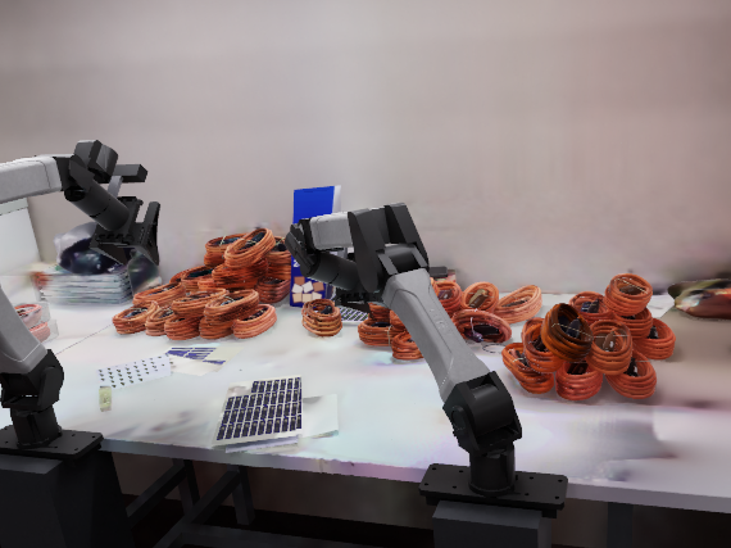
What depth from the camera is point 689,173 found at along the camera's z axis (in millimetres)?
1544

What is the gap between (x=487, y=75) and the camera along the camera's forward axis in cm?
164.5

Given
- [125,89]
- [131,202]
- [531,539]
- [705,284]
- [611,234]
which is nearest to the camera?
[531,539]

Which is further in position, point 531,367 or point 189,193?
point 189,193

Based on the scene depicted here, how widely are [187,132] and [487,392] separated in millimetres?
1326

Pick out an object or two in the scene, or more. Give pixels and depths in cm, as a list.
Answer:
- orange coil (554, 327): 120.0 cm

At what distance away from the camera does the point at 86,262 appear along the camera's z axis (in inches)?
78.12

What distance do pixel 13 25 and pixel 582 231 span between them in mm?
1607

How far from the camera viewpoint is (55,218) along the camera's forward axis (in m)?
2.21

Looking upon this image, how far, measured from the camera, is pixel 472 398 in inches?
35.86

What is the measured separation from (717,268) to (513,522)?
99.1 centimetres

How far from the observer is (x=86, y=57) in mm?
2010

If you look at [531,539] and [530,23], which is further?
[530,23]

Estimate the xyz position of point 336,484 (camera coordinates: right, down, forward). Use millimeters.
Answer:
(-84, 645, 2149)

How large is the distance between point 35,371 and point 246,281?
0.73 meters

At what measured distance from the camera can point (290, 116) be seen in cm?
185.0

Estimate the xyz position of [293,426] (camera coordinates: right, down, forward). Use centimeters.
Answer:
(-11.7, 25.5, 118.3)

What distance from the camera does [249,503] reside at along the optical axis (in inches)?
87.09
